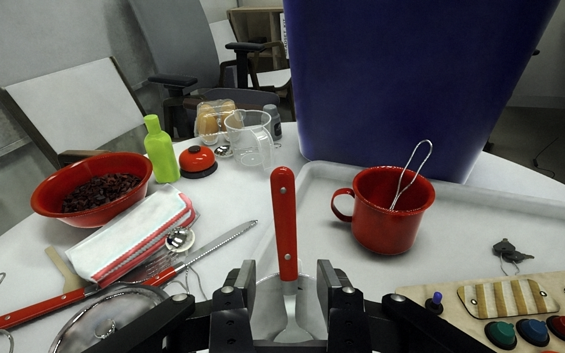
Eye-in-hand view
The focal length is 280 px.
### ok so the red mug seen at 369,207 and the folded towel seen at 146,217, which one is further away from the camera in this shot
The folded towel

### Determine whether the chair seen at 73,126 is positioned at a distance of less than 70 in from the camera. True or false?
True

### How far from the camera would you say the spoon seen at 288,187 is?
7.9 in

